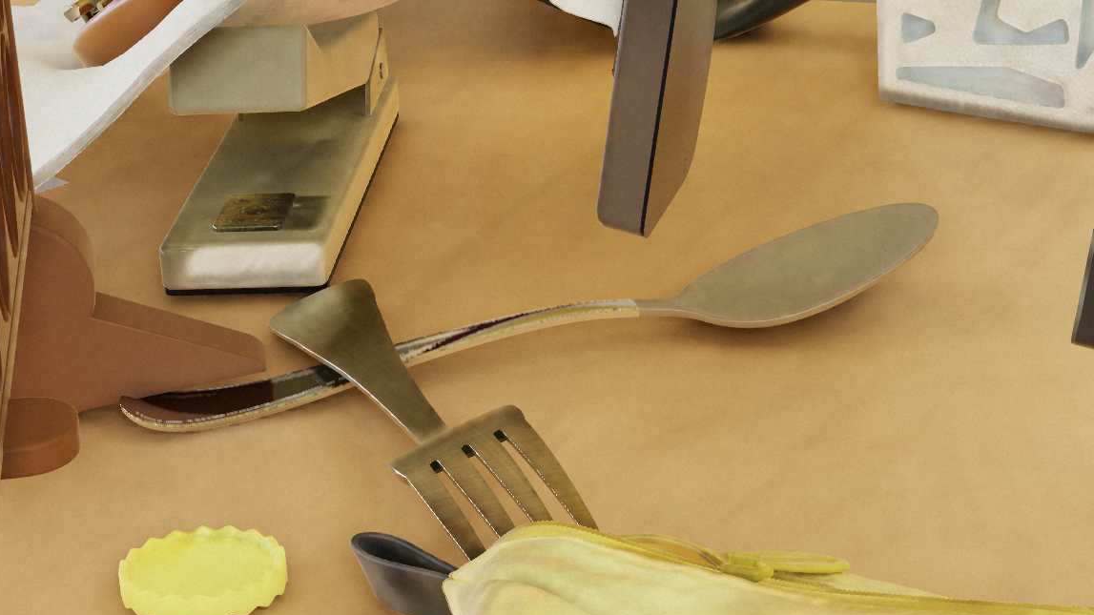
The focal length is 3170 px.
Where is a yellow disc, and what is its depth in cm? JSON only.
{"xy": [204, 575], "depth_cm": 59.8}
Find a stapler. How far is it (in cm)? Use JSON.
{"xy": [298, 133], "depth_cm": 82.5}
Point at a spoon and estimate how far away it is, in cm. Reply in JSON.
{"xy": [781, 297], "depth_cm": 72.0}
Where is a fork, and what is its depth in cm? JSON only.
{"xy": [361, 356], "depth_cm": 67.9}
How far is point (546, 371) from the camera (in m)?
0.70
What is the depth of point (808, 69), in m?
0.89
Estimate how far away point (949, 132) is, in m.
0.83
